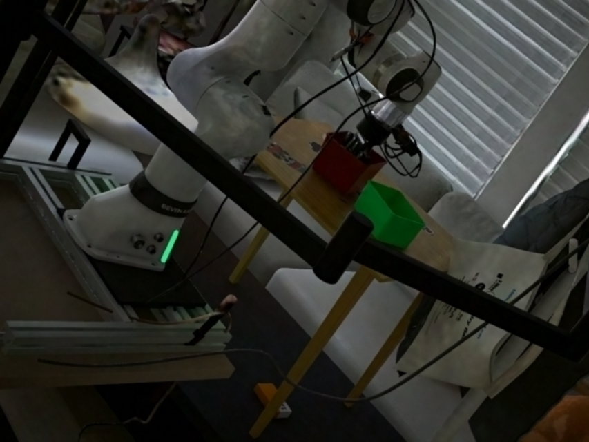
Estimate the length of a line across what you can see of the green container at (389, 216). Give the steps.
Real size ≈ 16.4 cm
Edges: (366, 186), (410, 243)
Apparent size = √((410 - 366)² + (243 - 186)²) = 72 px
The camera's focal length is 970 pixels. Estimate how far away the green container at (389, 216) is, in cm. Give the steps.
Distance = focal length × real size / apparent size = 970 × 16.4 / 72 = 220.9 cm
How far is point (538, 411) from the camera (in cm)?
226.5
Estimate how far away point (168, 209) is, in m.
1.81
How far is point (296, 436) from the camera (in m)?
2.32
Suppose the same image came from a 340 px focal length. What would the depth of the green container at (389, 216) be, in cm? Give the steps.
Distance = focal length × real size / apparent size = 340 × 16.4 / 72 = 77.4 cm
